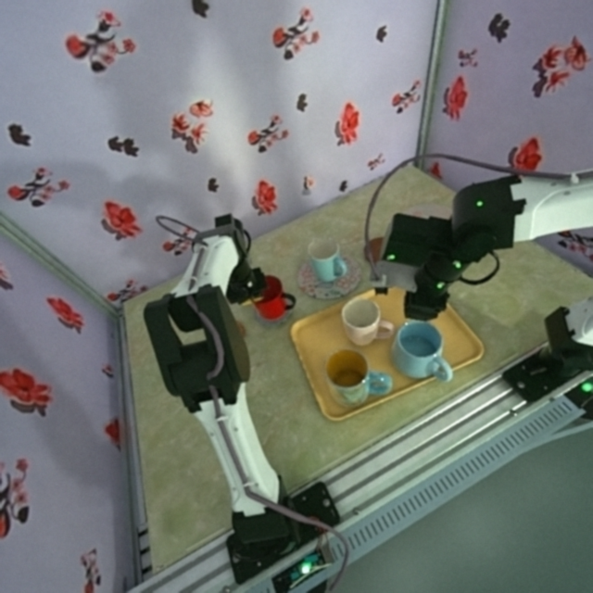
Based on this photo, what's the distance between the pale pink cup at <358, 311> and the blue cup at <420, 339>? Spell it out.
One hundred fifty-two millimetres.

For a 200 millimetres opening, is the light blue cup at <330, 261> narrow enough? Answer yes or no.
Yes.

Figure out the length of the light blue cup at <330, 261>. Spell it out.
One hundred twenty-one millimetres.

